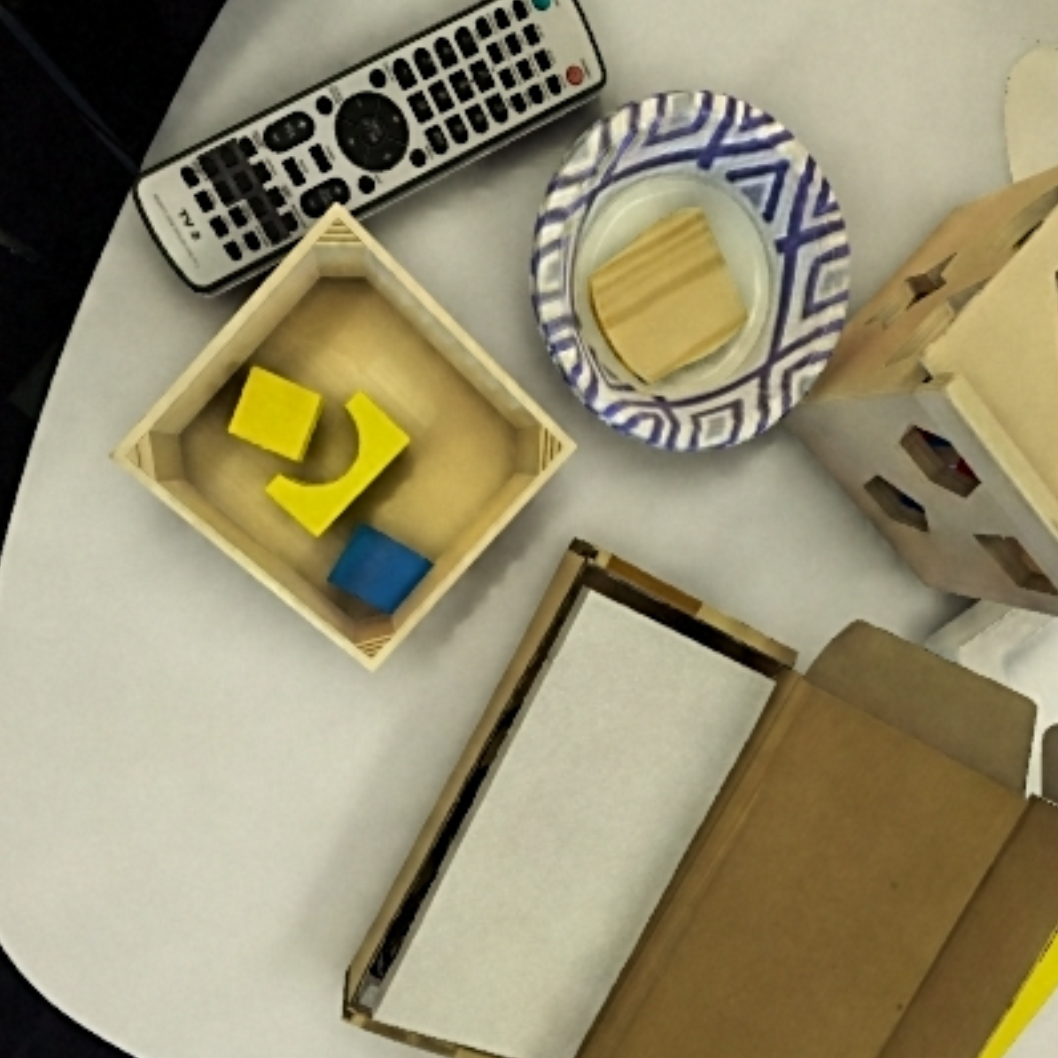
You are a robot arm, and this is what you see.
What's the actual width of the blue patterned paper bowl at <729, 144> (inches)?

About 6.0 inches.

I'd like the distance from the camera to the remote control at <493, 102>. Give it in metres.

About 0.379 metres.

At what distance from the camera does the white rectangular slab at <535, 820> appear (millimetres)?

About 422 millimetres.

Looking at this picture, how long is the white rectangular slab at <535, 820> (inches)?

About 9.0 inches.

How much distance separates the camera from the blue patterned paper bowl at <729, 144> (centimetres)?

About 40.0 centimetres.

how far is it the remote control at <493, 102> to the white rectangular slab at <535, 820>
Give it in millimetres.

About 317 millimetres.

